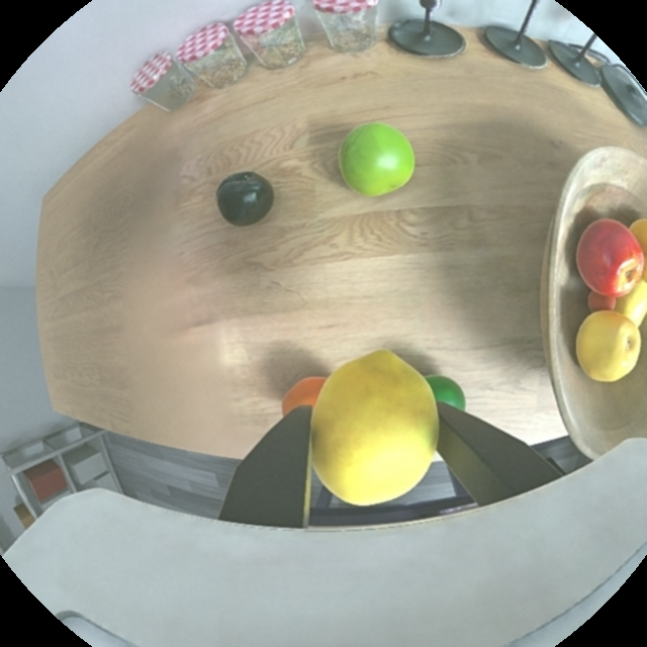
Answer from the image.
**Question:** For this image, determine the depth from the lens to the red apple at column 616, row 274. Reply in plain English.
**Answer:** The red apple at column 616, row 274 is at a depth of 14.8 cm.

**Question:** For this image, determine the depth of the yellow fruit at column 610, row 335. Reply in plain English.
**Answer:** The yellow fruit at column 610, row 335 is at a depth of 15.8 cm.

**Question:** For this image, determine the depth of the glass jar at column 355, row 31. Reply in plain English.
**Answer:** The glass jar at column 355, row 31 is at a depth of 21.3 cm.

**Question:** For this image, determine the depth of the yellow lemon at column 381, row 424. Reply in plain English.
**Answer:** The yellow lemon at column 381, row 424 is at a depth of 10.4 cm.

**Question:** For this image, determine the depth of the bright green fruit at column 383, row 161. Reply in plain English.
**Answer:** The bright green fruit at column 383, row 161 is at a depth of 21.0 cm.

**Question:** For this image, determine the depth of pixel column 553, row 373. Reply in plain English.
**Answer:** Pixel column 553, row 373 is at a depth of 15.0 cm.

